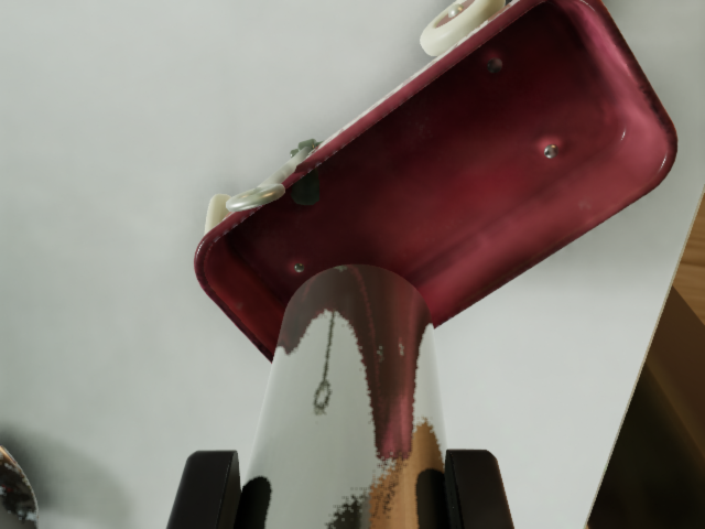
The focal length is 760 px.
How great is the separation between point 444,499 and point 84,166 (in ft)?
0.466

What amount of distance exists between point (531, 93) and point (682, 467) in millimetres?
400

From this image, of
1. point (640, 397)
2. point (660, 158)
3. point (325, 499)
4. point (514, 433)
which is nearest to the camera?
point (325, 499)

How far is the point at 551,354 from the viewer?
228 mm

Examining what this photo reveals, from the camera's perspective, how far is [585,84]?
6.55 inches

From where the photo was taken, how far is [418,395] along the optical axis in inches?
4.58

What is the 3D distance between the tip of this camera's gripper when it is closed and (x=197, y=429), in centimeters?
14.0

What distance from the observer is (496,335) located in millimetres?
225

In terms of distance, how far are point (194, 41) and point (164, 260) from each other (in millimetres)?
62

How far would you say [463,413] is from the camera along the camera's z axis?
237 mm

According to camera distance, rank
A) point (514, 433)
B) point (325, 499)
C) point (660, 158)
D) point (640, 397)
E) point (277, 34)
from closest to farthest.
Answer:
1. point (325, 499)
2. point (660, 158)
3. point (277, 34)
4. point (514, 433)
5. point (640, 397)

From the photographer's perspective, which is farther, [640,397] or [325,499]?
[640,397]

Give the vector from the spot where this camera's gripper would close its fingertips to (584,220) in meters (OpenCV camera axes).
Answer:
(0.051, -0.043, 0.053)

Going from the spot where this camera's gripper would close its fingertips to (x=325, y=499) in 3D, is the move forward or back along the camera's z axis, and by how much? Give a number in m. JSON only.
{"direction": "back", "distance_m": 0.018}

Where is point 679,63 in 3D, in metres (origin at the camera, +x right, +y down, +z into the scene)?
(0.082, -0.051, 0.190)

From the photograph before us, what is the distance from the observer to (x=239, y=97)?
7.59 inches

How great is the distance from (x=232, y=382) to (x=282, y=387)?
117mm

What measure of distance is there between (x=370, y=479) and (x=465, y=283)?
3.37 inches

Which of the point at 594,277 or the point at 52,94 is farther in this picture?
the point at 594,277

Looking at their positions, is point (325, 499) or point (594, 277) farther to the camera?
point (594, 277)

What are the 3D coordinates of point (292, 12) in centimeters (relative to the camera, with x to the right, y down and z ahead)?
(-1.5, -6.1, 18.4)

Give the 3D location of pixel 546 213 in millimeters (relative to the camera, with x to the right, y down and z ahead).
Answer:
(44, -12, 172)

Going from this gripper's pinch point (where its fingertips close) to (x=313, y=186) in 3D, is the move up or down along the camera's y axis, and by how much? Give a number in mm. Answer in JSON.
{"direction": "up", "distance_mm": 52}

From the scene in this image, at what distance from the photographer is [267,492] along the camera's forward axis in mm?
96

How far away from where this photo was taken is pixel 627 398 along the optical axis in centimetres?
23.6

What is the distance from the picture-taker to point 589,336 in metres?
0.225

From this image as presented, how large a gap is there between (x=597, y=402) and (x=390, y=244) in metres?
0.099
